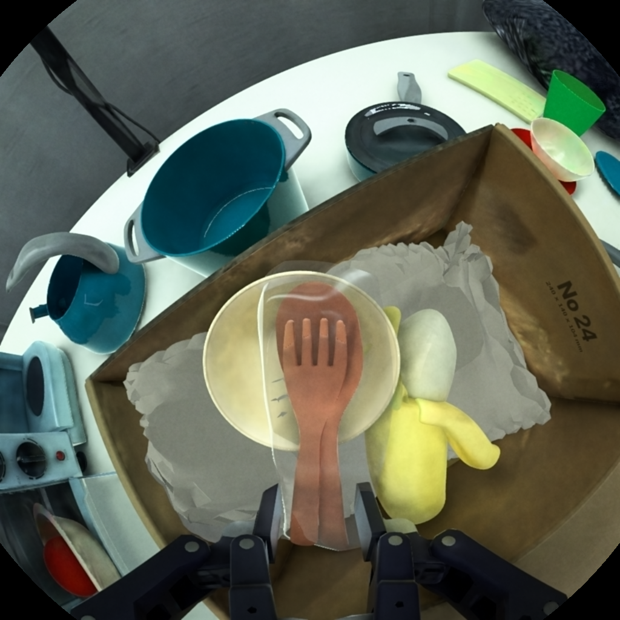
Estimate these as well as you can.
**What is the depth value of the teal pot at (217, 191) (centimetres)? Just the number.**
22.4

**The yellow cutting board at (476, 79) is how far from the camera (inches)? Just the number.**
8.5

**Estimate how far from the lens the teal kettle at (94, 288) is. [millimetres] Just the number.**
184

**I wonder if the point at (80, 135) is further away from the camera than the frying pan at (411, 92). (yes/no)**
yes

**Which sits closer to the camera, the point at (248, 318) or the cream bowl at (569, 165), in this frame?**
point at (248, 318)

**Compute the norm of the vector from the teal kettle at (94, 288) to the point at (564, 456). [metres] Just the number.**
0.352

